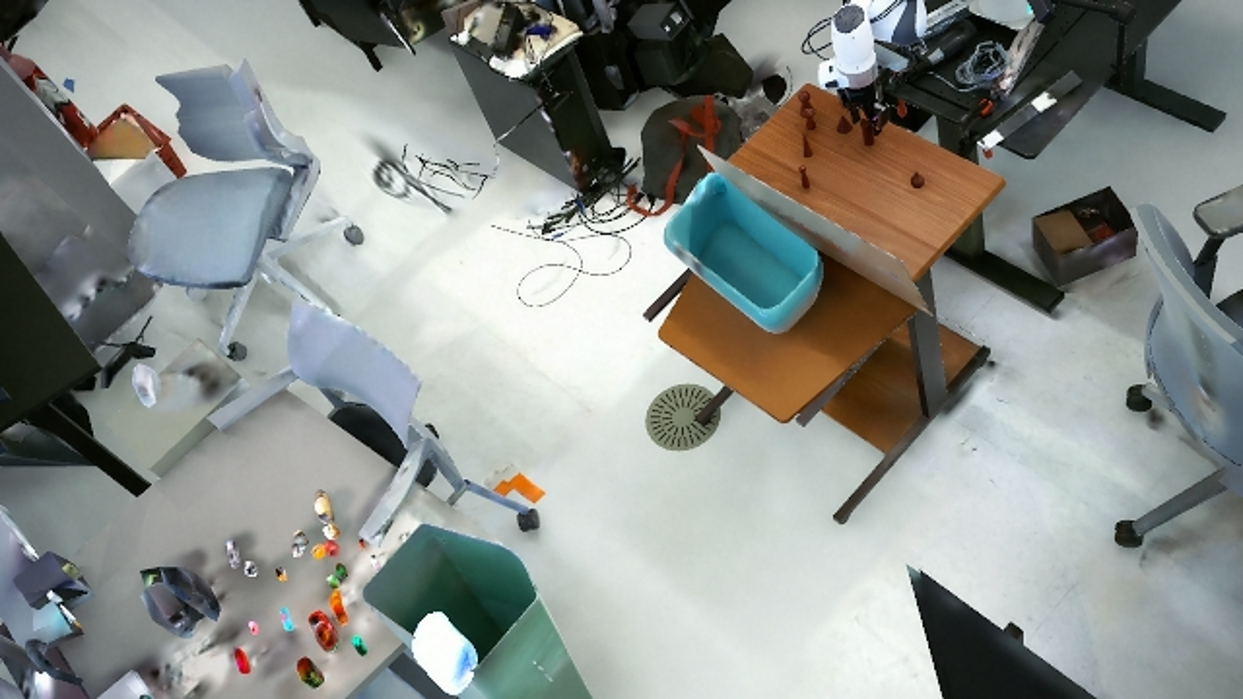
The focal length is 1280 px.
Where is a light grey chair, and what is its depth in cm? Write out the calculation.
Location: (265, 210)
Endpoints: (139, 271), (308, 148)
Size in the image = √((308 - 139)² + (271 - 148)²) = 209 px
True size ≈ 64.3 cm
Depth = focal length · true size / size in the image = 1280 · 64.3 / 209 = 393.8 cm
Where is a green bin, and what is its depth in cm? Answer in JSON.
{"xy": [469, 597], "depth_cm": 294.9}
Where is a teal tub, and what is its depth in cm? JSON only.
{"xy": [711, 216], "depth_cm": 321.2}
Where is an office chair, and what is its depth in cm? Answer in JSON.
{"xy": [1187, 334], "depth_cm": 244.7}
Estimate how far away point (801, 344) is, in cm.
299.0
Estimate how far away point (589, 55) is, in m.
4.133
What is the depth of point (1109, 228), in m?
3.643
